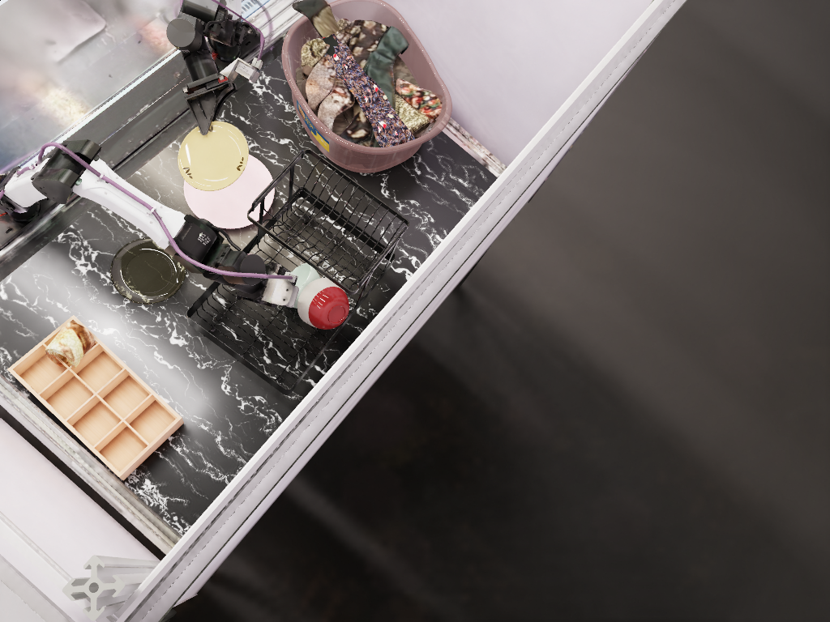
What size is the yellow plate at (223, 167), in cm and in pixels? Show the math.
True size ≈ 15.5 cm
Opposite edges: (178, 156), (248, 156)
Size in pixels = 248 - 178 = 70 px
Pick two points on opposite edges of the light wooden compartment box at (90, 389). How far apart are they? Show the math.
True size ≈ 31.6 cm
Opposite edges: (40, 341), (154, 451)
Size in pixels = √((154 - 40)² + (451 - 341)²) = 158 px
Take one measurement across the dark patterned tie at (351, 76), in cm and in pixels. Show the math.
True size ≈ 32.2 cm
Opposite edges: (325, 37), (398, 143)
Size in pixels = √((398 - 325)² + (143 - 37)²) = 129 px
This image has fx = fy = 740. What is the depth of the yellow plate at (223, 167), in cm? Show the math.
Depth = focal length · true size / size in pixels = 740 · 15.5 / 70 = 163.9 cm
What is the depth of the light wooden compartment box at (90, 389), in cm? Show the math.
Depth = focal length · true size / size in pixels = 740 · 31.6 / 158 = 148.0 cm
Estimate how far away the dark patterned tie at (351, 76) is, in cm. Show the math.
Depth = focal length · true size / size in pixels = 740 · 32.2 / 129 = 184.7 cm
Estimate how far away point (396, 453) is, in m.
2.382
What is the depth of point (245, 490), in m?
0.626
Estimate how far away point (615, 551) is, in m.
2.430
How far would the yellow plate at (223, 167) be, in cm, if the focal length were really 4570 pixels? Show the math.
Depth = focal length · true size / size in pixels = 4570 · 15.5 / 70 = 1011.9 cm
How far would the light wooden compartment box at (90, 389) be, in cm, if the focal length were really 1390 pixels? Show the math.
Depth = focal length · true size / size in pixels = 1390 · 31.6 / 158 = 278.0 cm
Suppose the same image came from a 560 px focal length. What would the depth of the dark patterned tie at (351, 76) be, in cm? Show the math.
Depth = focal length · true size / size in pixels = 560 · 32.2 / 129 = 139.8 cm
